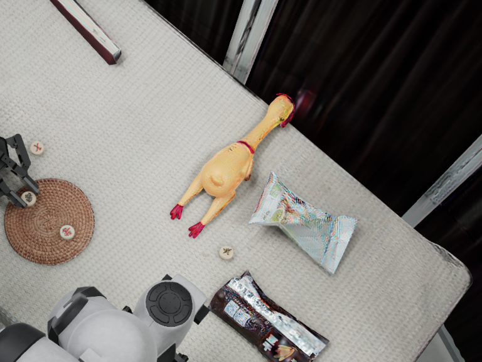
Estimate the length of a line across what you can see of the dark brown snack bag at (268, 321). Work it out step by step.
True span ≈ 8.3 cm
Endpoints: (250, 342), (281, 307)
Span in pixels = √((281 − 250)² + (342 − 307)²) = 47 px
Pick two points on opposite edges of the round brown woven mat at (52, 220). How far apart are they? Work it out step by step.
True span ≈ 15.8 cm
Endpoints: (15, 251), (85, 194)
Span in pixels = √((85 − 15)² + (251 − 194)²) = 90 px
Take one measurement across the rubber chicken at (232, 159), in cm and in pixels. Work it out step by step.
True span ≈ 7.1 cm
Endpoints: (221, 149), (250, 177)
Span in pixels = √((250 − 221)² + (177 − 149)²) = 40 px
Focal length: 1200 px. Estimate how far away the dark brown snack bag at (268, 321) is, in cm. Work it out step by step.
Distance = focal length × true span ÷ span in pixels = 1200 × 8.3 ÷ 47 = 211.9 cm
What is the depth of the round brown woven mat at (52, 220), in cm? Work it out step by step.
Distance = focal length × true span ÷ span in pixels = 1200 × 15.8 ÷ 90 = 210.7 cm
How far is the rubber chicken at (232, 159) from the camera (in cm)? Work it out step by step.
Distance = focal length × true span ÷ span in pixels = 1200 × 7.1 ÷ 40 = 213.0 cm
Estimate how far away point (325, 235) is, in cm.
214.2
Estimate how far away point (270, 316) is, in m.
2.073
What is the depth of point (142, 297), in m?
1.727
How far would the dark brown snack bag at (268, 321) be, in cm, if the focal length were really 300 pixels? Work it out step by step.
Distance = focal length × true span ÷ span in pixels = 300 × 8.3 ÷ 47 = 53.0 cm
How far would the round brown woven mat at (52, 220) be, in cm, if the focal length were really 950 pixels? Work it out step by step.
Distance = focal length × true span ÷ span in pixels = 950 × 15.8 ÷ 90 = 166.8 cm
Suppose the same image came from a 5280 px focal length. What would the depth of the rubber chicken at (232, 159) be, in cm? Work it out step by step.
Distance = focal length × true span ÷ span in pixels = 5280 × 7.1 ÷ 40 = 937.2 cm
